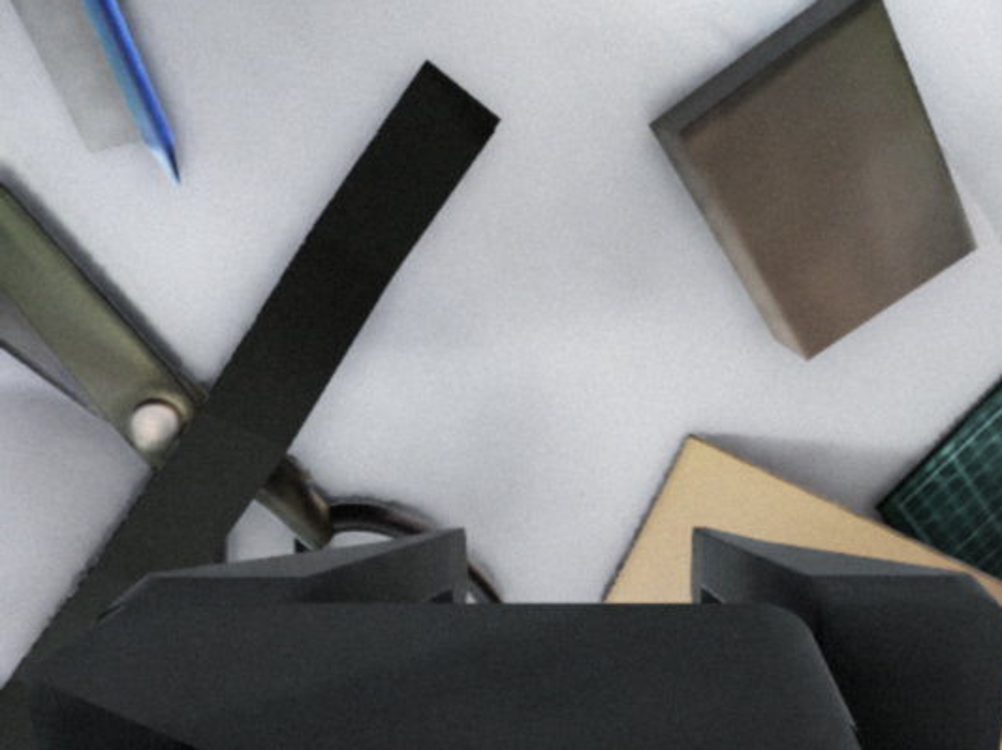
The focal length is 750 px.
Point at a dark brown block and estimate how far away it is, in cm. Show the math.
Pixel: (843, 121)
Endpoints: (714, 238), (926, 113)
Size in pixels = √((926 − 714)² + (238 − 113)²) = 246 px
Actual size ≈ 7.2 cm
Depth = focal length × actual size / size in pixels = 750 × 7.2 / 246 = 22.0 cm
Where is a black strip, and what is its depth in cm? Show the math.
Pixel: (316, 279)
Endpoints: (205, 398), (286, 453)
Size in pixels = √((286 − 205)² + (453 − 398)²) = 98 px
Actual size ≈ 2.5 cm
Depth = focal length × actual size / size in pixels = 750 × 2.5 / 98 = 19.1 cm
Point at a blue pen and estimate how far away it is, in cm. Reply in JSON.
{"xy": [115, 49], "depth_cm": 16.5}
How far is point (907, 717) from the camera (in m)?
0.08
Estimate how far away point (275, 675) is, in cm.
6.6
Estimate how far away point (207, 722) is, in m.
0.06
